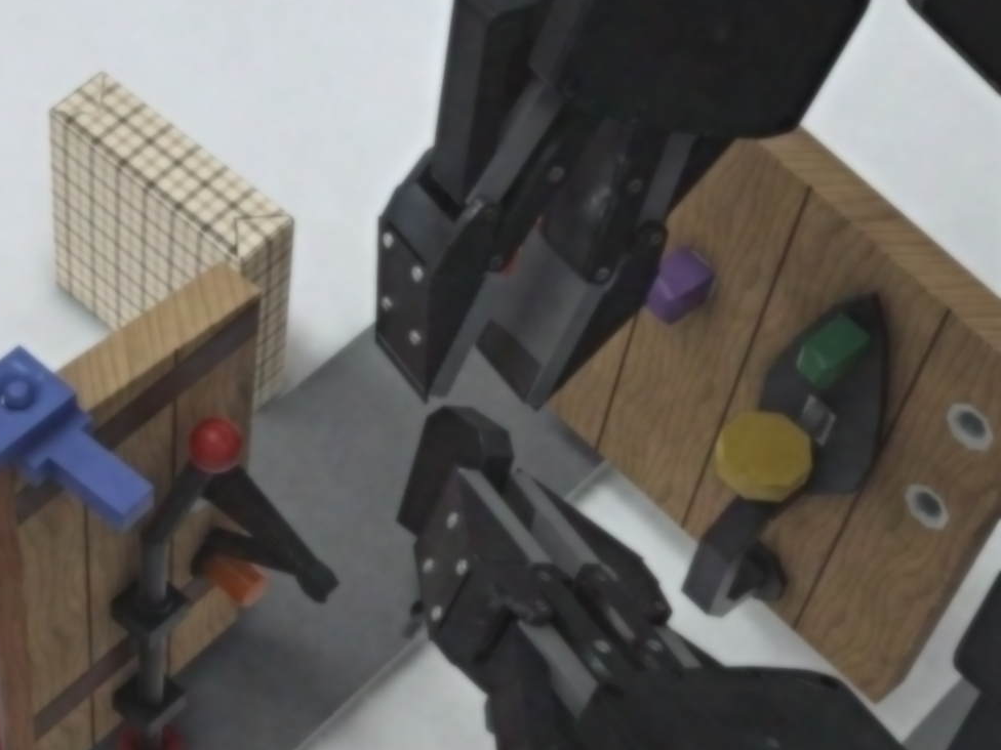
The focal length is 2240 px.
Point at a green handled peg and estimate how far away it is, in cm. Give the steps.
Position in the image: (817, 361)
Opposite edges: (803, 374), (861, 330)
Size in pixels = √((861 − 803)² + (374 − 330)²) = 73 px
Actual size ≈ 2.2 cm
Distance from the camera = focal length × actual size ÷ size in pixels = 2240 × 2.2 ÷ 73 = 67.5 cm
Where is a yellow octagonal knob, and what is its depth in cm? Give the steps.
Position in the image: (770, 446)
Opposite edges: (723, 428), (811, 458)
Size in pixels = √((811 − 723)² + (458 − 428)²) = 93 px
Actual size ≈ 2.9 cm
Distance from the camera = focal length × actual size ÷ size in pixels = 2240 × 2.9 ÷ 93 = 69.8 cm
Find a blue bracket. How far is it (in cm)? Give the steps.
Position in the image: (96, 485)
Opposite edges: (43, 434), (128, 528)
Size in pixels = √((128 − 43)² + (528 − 434)²) = 127 px
Actual size ≈ 3.3 cm
Distance from the camera = focal length × actual size ÷ size in pixels = 2240 × 3.3 ÷ 127 = 58.2 cm
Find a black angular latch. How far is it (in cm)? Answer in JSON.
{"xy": [267, 531], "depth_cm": 68.3}
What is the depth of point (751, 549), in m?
0.793
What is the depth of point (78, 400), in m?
0.603
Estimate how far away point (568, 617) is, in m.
0.522
